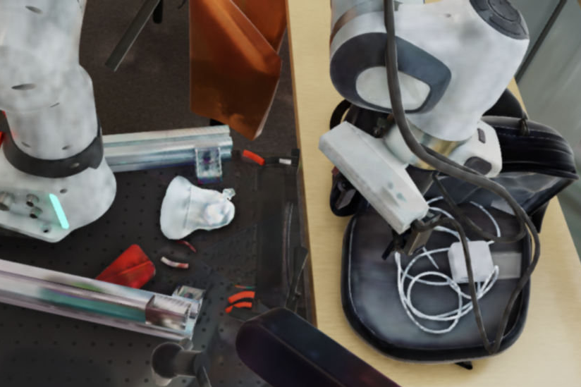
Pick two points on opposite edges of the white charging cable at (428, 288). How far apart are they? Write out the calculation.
Real span ≈ 8.1 cm
Endpoints: (401, 300), (451, 279)
Apparent span = √((451 - 401)² + (300 - 279)²) = 54 px
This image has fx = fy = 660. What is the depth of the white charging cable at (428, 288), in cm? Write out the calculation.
Depth = focal length × real span / apparent span = 660 × 8.1 / 54 = 99.0 cm
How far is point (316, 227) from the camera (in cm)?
107.8
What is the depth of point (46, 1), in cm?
65.9
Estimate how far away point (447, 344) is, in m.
0.944
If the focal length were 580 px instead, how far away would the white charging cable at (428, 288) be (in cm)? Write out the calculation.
Depth = focal length × real span / apparent span = 580 × 8.1 / 54 = 87.0 cm
